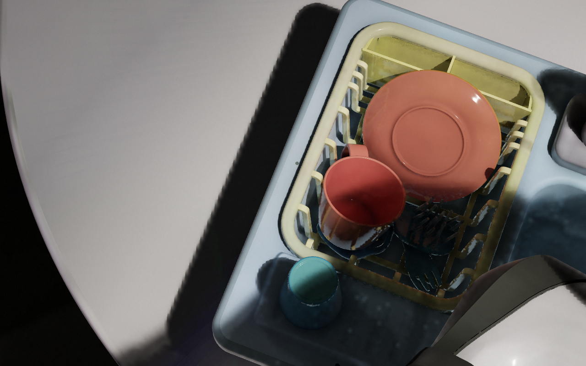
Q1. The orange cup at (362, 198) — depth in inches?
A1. The range from the camera to the orange cup at (362, 198) is 41.7 inches.

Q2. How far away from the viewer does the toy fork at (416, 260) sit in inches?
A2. The distance from the camera to the toy fork at (416, 260) is 41.4 inches.

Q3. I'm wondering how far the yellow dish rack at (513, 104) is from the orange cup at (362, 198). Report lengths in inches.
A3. The distance of the orange cup at (362, 198) from the yellow dish rack at (513, 104) is about 4.9 inches.

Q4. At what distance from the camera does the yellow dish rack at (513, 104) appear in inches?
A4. Measured from the camera, the yellow dish rack at (513, 104) is 40.4 inches away.

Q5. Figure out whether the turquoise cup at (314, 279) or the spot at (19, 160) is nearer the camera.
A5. Of the two, the spot at (19, 160) and the turquoise cup at (314, 279), the one nearest the camera is the turquoise cup at (314, 279).

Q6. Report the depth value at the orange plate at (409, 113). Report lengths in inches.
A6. The orange plate at (409, 113) has a depth from the camera of 40.8 inches.

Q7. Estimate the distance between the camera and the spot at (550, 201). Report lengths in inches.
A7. Seen from the camera, the spot at (550, 201) lies at a depth of 41.3 inches.

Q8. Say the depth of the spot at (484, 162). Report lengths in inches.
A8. The camera is separated from the spot at (484, 162) by 40.9 inches.

